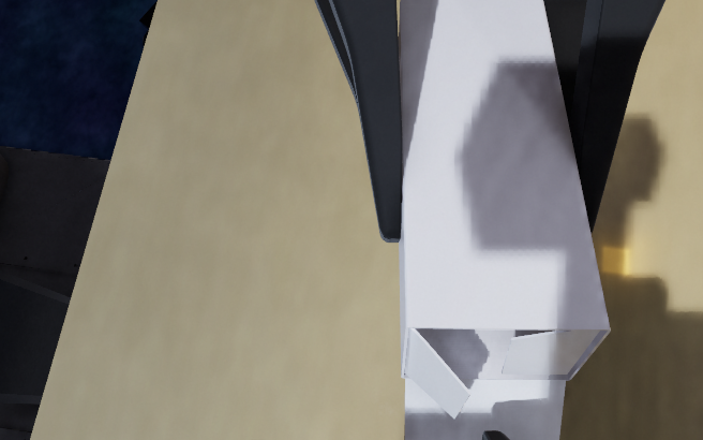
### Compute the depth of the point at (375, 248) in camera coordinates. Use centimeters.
It's 26.4cm away.

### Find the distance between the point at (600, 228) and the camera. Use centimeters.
Estimated at 26.3cm.

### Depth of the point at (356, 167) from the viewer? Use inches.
10.8in or so.

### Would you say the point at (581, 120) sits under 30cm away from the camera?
Yes.

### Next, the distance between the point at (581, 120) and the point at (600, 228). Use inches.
Best guess: 6.6in.

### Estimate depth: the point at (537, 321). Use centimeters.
9.4cm.

